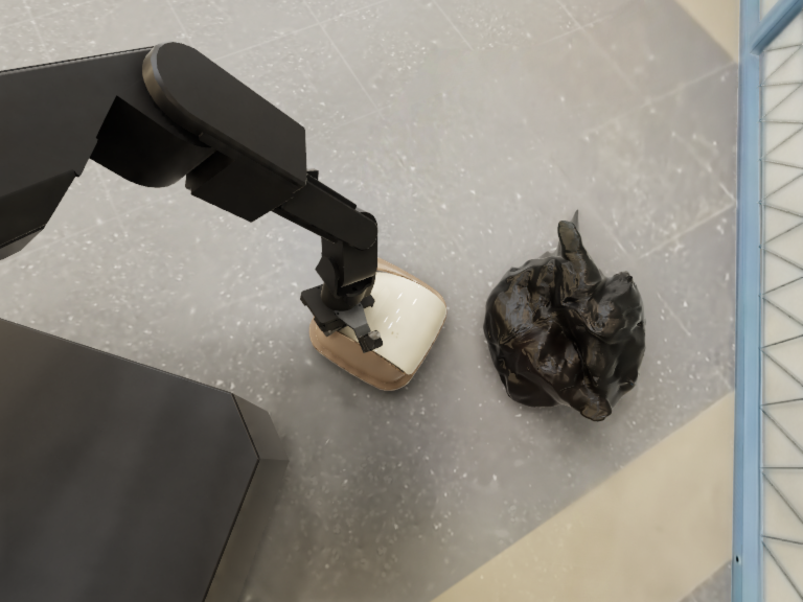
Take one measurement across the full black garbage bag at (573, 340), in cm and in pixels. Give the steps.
Actual size ~ 28.2 cm
Edge pixels: (513, 266), (621, 398)
Size in the image = sqrt((621 - 513)**2 + (398 - 266)**2) = 171 px
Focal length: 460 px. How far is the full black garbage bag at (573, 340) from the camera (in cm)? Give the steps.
Depth = focal length * actual size / size in the image = 460 * 28.2 / 171 = 75.9 cm
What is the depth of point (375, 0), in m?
1.14
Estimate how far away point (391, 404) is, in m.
0.82
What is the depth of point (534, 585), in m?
0.74
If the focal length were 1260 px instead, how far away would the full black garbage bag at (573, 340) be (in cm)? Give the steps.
Depth = focal length * actual size / size in the image = 1260 * 28.2 / 171 = 207.8 cm
